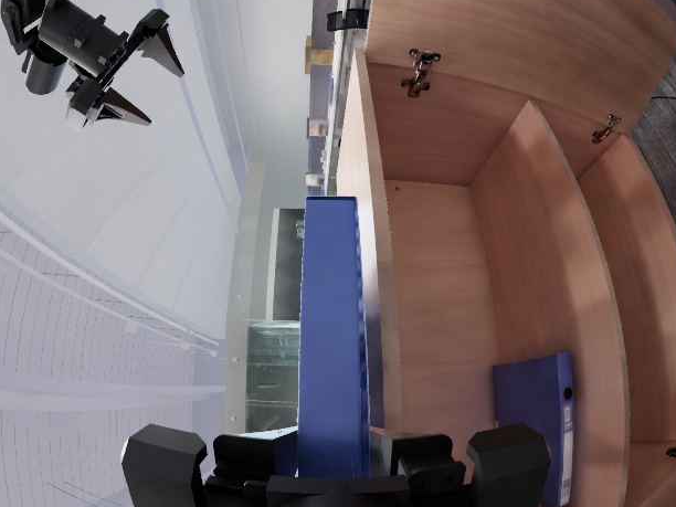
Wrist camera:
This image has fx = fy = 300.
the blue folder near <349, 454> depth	5.6 inches.
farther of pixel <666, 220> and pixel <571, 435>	Pixel <666, 220>.
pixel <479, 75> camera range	19.7 inches.
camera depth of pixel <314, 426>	5.8 inches.
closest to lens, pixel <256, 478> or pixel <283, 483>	Pixel <283, 483>.
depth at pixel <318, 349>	6.7 inches.
